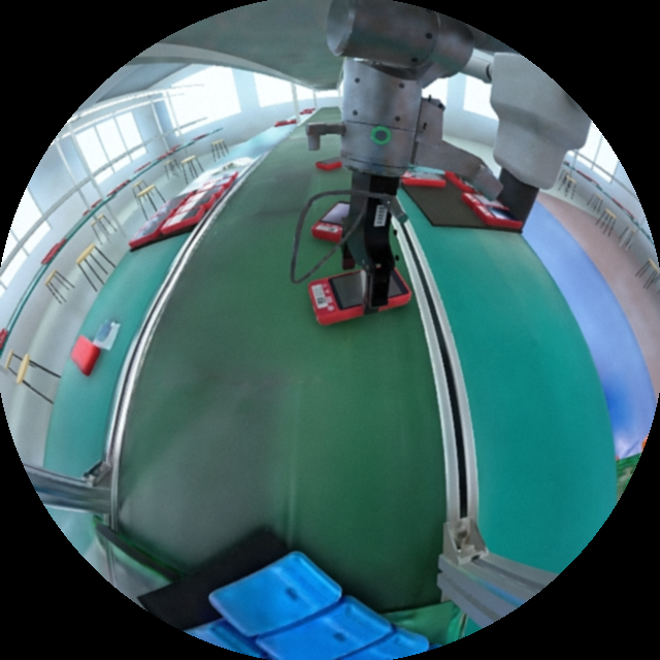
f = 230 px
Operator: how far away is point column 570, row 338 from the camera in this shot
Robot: Approximately 9.2 inches
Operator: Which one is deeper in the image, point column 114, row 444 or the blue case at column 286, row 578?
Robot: Point column 114, row 444
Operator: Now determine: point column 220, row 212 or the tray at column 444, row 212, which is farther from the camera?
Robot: Point column 220, row 212
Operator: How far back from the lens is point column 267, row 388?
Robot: Approximately 9.5 inches
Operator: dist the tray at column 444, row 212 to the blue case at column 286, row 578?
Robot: Approximately 24.0 inches
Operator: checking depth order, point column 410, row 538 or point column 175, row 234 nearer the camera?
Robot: Point column 410, row 538
